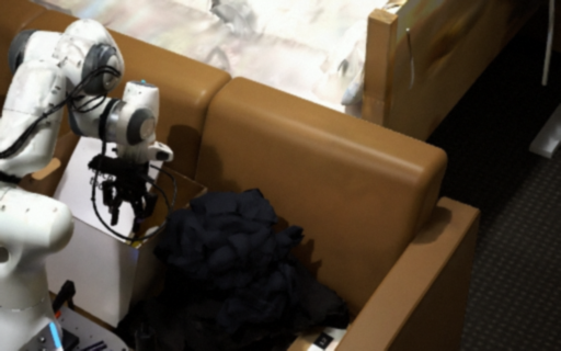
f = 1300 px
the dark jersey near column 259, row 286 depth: 2.95 m
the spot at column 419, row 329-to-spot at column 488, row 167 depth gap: 1.36 m
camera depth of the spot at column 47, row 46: 2.48 m
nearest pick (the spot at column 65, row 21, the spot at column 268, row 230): the spot at column 268, row 230
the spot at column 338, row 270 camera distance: 3.10 m
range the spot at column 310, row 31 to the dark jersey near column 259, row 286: 1.02 m
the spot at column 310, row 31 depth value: 3.71 m
